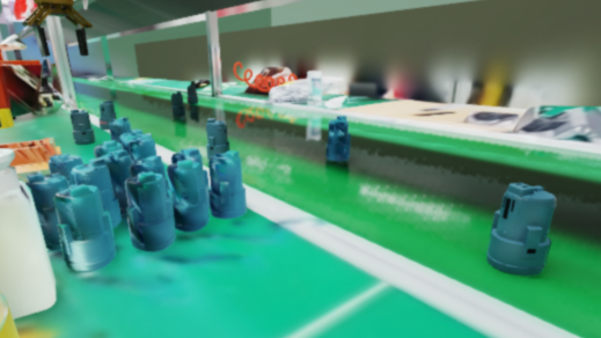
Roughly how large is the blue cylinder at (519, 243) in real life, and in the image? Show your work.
Actual size ≈ 7.9 cm
Opposite edges: (513, 275), (530, 186)
Apparent size = √((530 − 513)² + (275 − 186)²) = 91 px
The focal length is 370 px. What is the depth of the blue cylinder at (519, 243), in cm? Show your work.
Distance from the camera = focal length × actual size ÷ apparent size = 370 × 7.9 ÷ 91 = 32.1 cm
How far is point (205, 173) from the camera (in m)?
0.46
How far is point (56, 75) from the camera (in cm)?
148.5
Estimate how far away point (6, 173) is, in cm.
25.6
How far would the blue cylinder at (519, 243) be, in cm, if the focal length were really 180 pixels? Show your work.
Distance from the camera = focal length × actual size ÷ apparent size = 180 × 7.9 ÷ 91 = 15.6 cm
